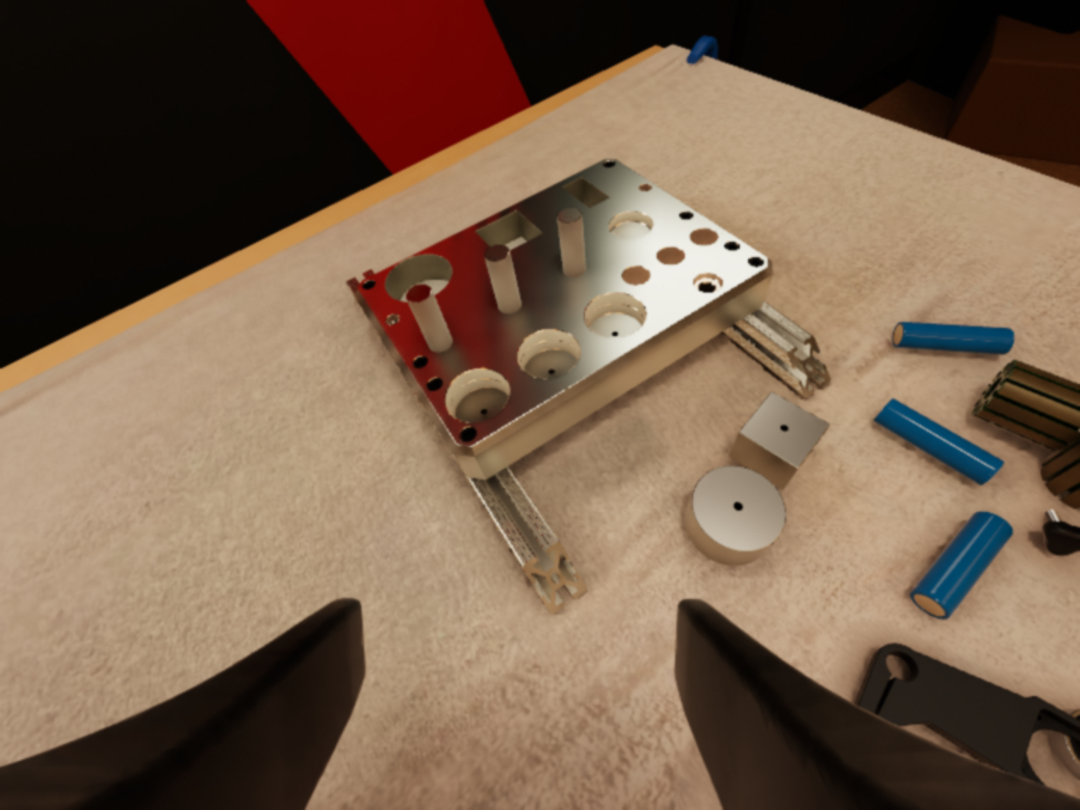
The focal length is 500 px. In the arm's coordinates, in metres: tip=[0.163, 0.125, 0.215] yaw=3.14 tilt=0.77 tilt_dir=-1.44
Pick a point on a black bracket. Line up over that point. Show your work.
Black bracket: at (952, 706)
Spot straight below the gripper: (576, 696)
Error right in the image ≈ 0.175 m
Error up in the image ≈ -0.007 m
Image right, in the arm's axes = (cos(yaw), sin(yaw)) = (cos(3.14), sin(3.14)) = (-1.000, 0.002)
Image up, in the arm's axes = (-sin(yaw), cos(yaw)) = (-0.002, -1.000)
Move = error right × image right + error up × image up = 0.175 × (-1.000, 0.002) + (-0.007) × (-0.002, -1.000) = (-0.175, 0.007) m
New position = tip + move = (0.163, 0.125) + (-0.175, 0.007) = (-0.012, 0.132) m
Distance to move = √((-0.175)² + 0.007²) = 0.175 m
Already lined up (within 0.02 m)? 0.175 ≥ 0.02, so no
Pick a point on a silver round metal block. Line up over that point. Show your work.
Silver round metal block: at (755, 521)
Spot straight below the gripper: (576, 696)
Error right in the image ≈ 0.104 m
Error up in the image ≈ 0.080 m
Image right, in the arm's axes = (cos(yaw), sin(yaw)) = (cos(3.14), sin(3.14)) = (-1.000, 0.002)
Image up, in the arm's axes = (-sin(yaw), cos(yaw)) = (-0.002, -1.000)
Move = error right × image right + error up × image up = 0.104 × (-1.000, 0.002) + 0.080 × (-0.002, -1.000) = (-0.104, -0.080) m
New position = tip + move = (0.163, 0.125) + (-0.104, -0.080) = (0.059, 0.045) m
Distance to move = √((-0.104)² + (-0.080)²) = 0.131 m
Already lined up (within 0.02 m)? 0.131 ≥ 0.02, so no
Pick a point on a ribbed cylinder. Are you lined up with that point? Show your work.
Ribbed cylinder: at (1042, 397)
Spot straight below the gripper: (576, 696)
Error right in the image ≈ 0.275 m
Error up in the image ≈ 0.142 m
Image right, in the arm's axes = (cos(yaw), sin(yaw)) = (cos(3.14), sin(3.14)) = (-1.000, 0.002)
Image up, in the arm's axes = (-sin(yaw), cos(yaw)) = (-0.002, -1.000)
Move = error right × image right + error up × image up = 0.275 × (-1.000, 0.002) + 0.142 × (-0.002, -1.000) = (-0.275, -0.141) m
New position = tip + move = (0.163, 0.125) + (-0.275, -0.141) = (-0.112, -0.016) m
Distance to move = √((-0.275)² + (-0.141)²) = 0.309 m
Lined up (within 0.02 m)? 0.309 ≥ 0.02, so no
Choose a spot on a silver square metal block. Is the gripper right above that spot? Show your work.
Silver square metal block: at (776, 454)
Spot straight below the gripper: (576, 696)
Error right in the image ≈ 0.125 m
Error up in the image ≈ 0.118 m
Image right, in the arm's axes = (cos(yaw), sin(yaw)) = (cos(3.14), sin(3.14)) = (-1.000, 0.002)
Image up, in the arm's axes = (-sin(yaw), cos(yaw)) = (-0.002, -1.000)
Move = error right × image right + error up × image up = 0.125 × (-1.000, 0.002) + 0.118 × (-0.002, -1.000) = (-0.125, -0.118) m
New position = tip + move = (0.163, 0.125) + (-0.125, -0.118) = (0.038, 0.007) m
Distance to move = √((-0.125)² + (-0.118)²) = 0.172 m
Lined up (within 0.02 m)? 0.172 ≥ 0.02, so no
